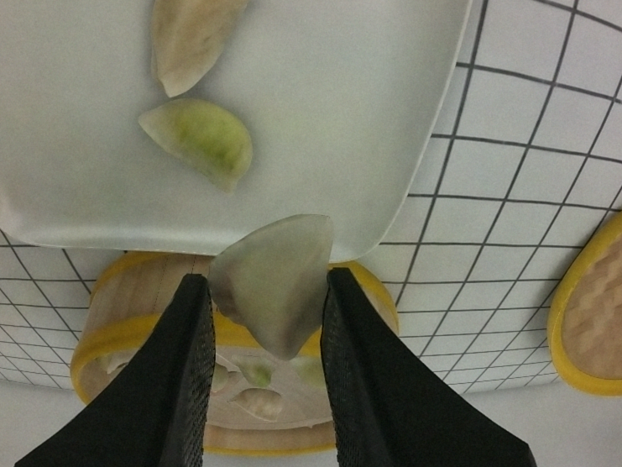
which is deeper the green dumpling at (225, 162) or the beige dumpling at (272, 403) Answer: the beige dumpling
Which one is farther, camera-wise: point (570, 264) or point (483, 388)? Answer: point (483, 388)
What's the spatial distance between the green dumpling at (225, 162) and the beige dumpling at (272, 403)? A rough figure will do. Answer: roughly 24 centimeters
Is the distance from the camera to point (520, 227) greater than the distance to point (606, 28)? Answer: yes
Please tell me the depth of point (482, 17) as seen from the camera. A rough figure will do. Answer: roughly 15 centimeters
